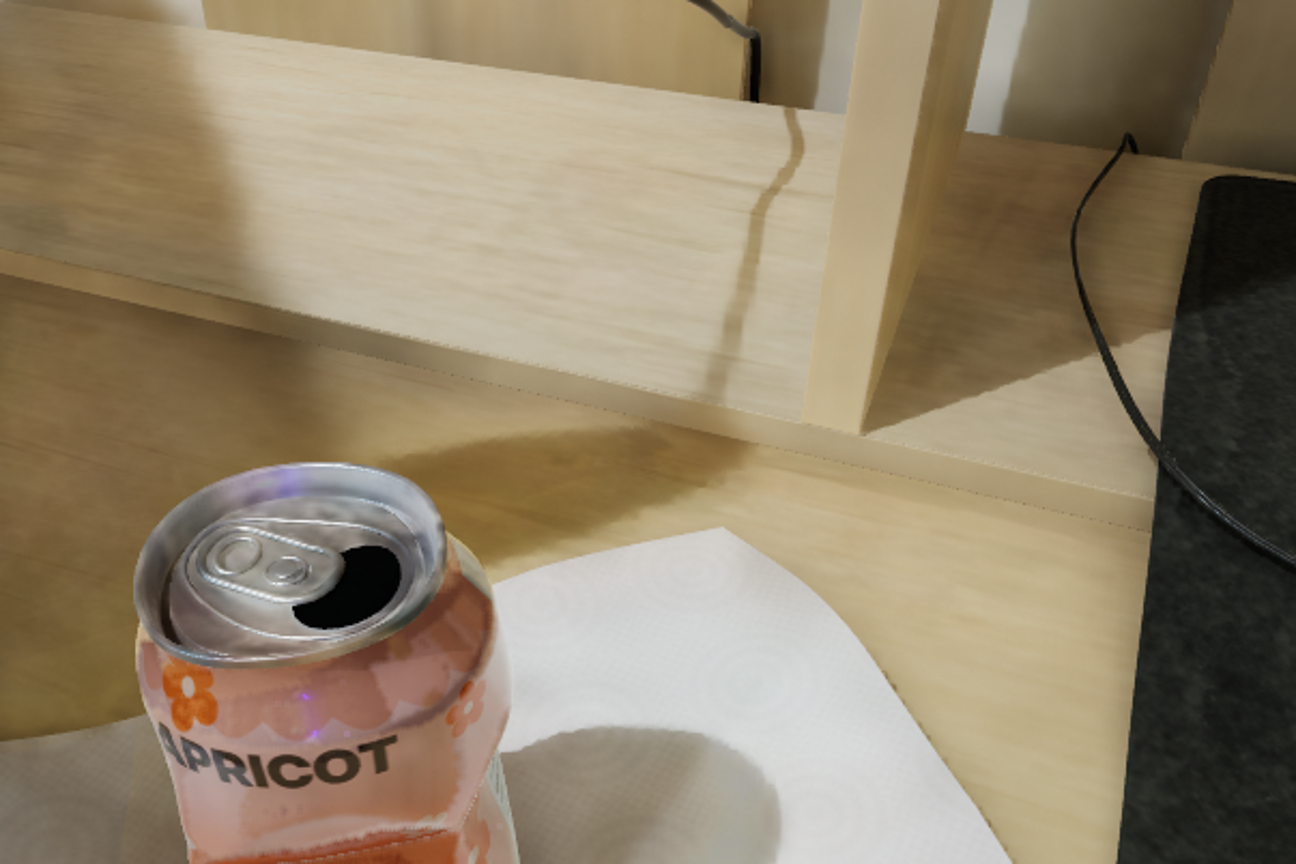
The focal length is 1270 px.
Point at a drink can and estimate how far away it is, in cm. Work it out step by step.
Pixel: (312, 605)
Edges: (176, 791), (513, 701)
Apparent size = √((513 - 176)² + (791 - 701)²) = 349 px
Physical size ≈ 6.2 cm
Depth = focal length × physical size / apparent size = 1270 × 6.2 / 349 = 22.6 cm
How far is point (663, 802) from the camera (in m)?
0.315
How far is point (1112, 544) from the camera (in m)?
0.381
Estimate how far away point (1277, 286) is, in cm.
45.6
